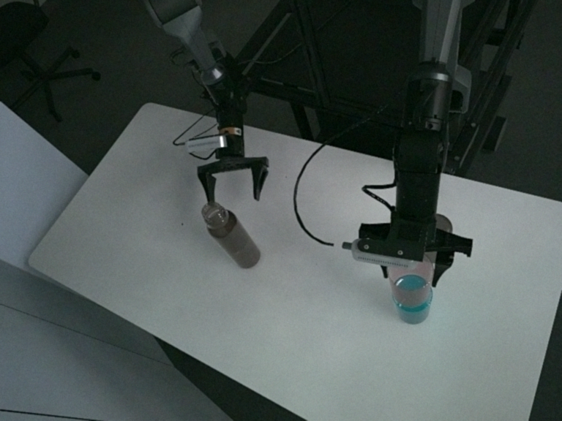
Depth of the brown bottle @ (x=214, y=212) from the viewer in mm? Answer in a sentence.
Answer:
The brown bottle @ (x=214, y=212) appears at a camera distance of 889 mm.
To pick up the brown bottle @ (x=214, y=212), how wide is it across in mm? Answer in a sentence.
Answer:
The brown bottle @ (x=214, y=212) measures 64 mm across.
